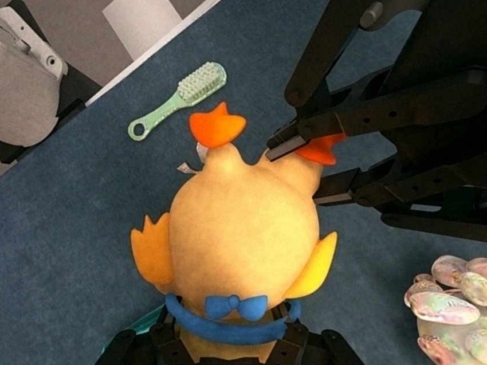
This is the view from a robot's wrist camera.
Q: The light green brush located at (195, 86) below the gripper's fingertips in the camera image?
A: No.
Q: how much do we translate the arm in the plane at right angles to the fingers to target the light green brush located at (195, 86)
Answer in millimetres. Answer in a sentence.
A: Pointing the fingers straight at the light green brush calls for a shift of 40mm to the left and 220mm up.
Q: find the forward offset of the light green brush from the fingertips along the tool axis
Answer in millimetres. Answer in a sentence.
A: Along the gripper's pointing direction, the light green brush lies ahead of the fingertips by 139mm.
